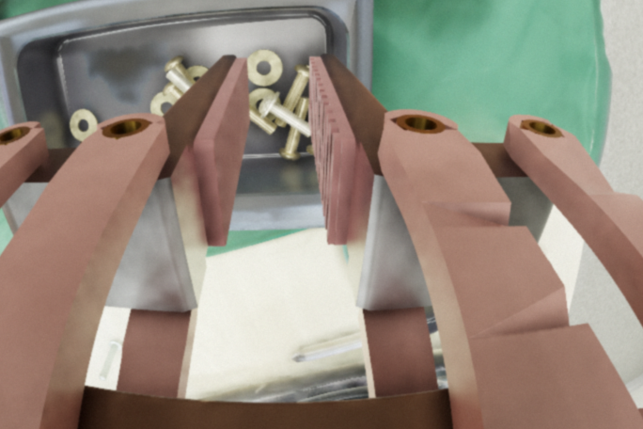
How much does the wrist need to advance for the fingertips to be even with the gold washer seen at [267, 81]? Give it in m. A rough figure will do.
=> 0.07
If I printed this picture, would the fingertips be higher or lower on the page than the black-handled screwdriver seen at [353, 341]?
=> Higher
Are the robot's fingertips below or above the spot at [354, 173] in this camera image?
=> Above
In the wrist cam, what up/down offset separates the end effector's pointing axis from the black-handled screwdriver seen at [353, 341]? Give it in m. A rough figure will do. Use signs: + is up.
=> -0.19
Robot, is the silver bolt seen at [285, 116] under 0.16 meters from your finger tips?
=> Yep
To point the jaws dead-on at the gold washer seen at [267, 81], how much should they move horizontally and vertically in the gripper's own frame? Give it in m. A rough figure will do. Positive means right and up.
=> [-0.01, -0.02]
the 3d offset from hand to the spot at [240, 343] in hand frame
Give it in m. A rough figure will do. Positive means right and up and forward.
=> [-0.03, -0.21, 0.07]
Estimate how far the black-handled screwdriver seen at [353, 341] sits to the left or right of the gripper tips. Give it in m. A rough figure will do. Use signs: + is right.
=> 0.05
